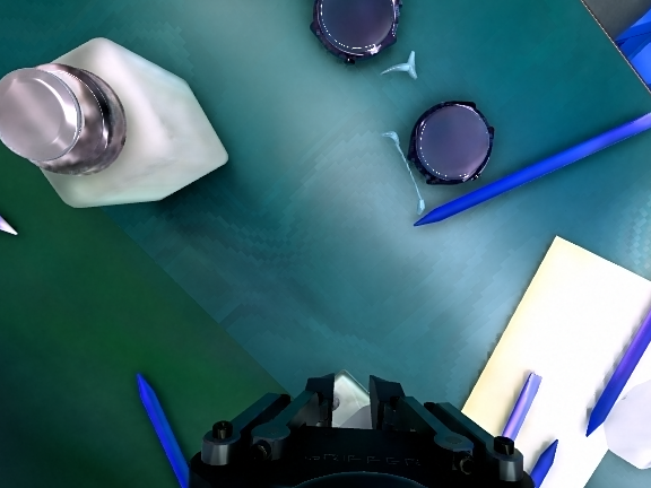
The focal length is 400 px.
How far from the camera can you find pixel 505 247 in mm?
246

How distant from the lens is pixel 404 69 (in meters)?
0.227

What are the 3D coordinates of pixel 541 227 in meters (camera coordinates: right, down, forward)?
(0.136, -0.010, 0.243)

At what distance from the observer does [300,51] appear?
0.234 metres

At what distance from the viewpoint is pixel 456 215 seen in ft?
0.803

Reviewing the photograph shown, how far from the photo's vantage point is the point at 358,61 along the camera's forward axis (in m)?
0.226

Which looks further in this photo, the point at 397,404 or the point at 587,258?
the point at 587,258

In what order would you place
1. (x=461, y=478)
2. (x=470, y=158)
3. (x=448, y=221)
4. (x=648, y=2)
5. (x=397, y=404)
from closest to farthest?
(x=461, y=478) < (x=397, y=404) < (x=470, y=158) < (x=448, y=221) < (x=648, y=2)

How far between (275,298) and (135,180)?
11.6 centimetres

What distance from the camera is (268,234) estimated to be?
25.4 cm

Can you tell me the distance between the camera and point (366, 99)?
0.776 feet

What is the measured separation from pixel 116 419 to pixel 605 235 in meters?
0.346

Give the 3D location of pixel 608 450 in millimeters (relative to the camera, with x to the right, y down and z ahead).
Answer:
(197, 143, 266)

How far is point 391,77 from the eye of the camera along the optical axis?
0.766 feet

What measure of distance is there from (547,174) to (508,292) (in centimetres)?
7.7

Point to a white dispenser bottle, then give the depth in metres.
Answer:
(161, 154), 0.168 metres

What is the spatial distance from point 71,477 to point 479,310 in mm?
308

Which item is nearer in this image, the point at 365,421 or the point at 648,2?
the point at 365,421
